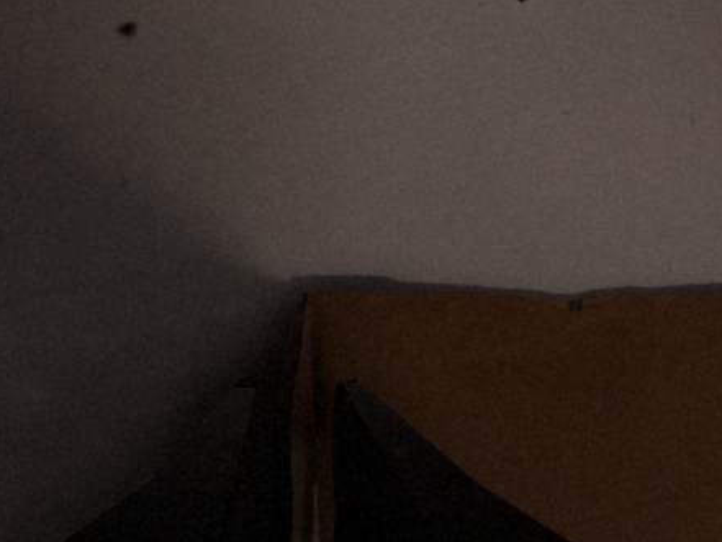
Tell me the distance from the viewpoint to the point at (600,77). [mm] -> 148 mm, roughly.
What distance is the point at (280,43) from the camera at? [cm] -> The camera is 9.0 cm from the point at (280,43).
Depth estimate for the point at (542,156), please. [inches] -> I'd say 5.1 in.
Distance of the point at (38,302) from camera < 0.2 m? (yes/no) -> Yes.
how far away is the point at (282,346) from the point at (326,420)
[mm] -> My estimate is 14 mm.
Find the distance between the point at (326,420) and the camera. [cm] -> 8.4 cm or so.
